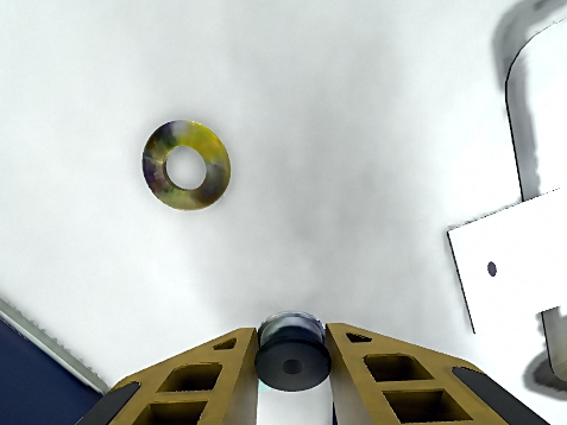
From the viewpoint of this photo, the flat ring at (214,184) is 0.12 meters away.
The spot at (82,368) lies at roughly 0.15 meters from the camera.
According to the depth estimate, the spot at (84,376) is 0.15 meters from the camera.
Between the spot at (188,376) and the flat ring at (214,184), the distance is 0.08 meters.
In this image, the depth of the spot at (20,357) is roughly 0.14 meters.
